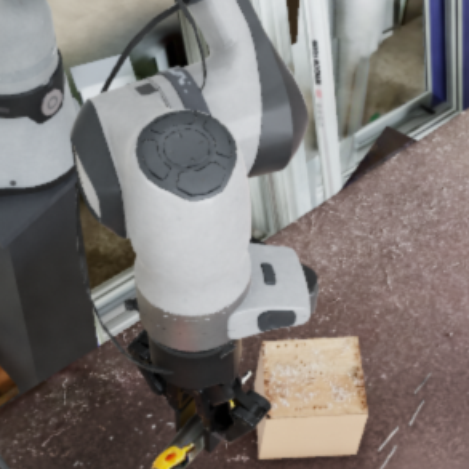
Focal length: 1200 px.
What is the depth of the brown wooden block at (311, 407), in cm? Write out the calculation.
Actual size ≈ 11.8 cm
Edge pixels: (308, 339), (314, 456)
Size in the image = √((314 - 308)² + (456 - 339)²) = 117 px
Depth = focal length · actual size / size in the image = 1200 · 11.8 / 117 = 121.0 cm
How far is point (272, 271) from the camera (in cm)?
91.6
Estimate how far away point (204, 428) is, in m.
1.033
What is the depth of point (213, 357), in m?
0.925
